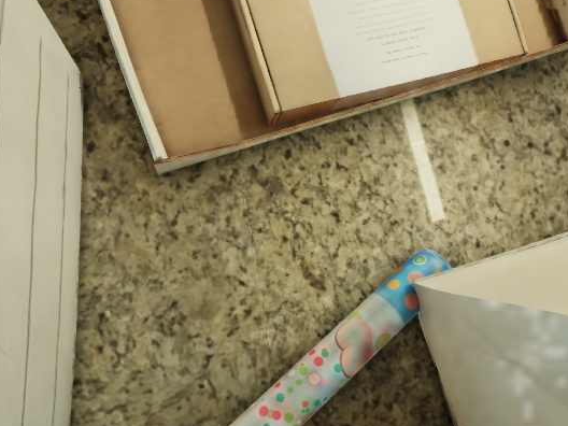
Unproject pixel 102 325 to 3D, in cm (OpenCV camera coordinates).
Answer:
(-13.5, 8.4, 27.6)

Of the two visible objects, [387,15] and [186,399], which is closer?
[186,399]

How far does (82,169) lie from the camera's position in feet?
0.950

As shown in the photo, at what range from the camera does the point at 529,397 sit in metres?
0.187

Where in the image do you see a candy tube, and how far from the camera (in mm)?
[382, 312], 289 mm

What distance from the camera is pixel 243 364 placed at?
293 mm

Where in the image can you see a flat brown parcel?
[360, 31]

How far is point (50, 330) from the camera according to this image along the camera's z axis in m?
0.224

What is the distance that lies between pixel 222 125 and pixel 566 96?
32.9 cm

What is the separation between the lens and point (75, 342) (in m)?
0.270

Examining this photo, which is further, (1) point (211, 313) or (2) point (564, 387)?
(1) point (211, 313)

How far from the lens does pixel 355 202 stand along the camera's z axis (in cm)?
33.2

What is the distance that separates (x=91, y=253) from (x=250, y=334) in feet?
0.438

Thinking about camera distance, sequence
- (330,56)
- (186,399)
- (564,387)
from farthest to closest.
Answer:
(330,56) > (186,399) > (564,387)

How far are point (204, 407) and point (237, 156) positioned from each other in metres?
0.196

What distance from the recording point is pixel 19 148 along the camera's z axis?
19.5cm

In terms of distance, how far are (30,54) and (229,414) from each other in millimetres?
267

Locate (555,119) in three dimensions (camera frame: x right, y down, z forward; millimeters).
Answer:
(254, -85, 386)

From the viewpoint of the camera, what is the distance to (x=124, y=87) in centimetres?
30.5
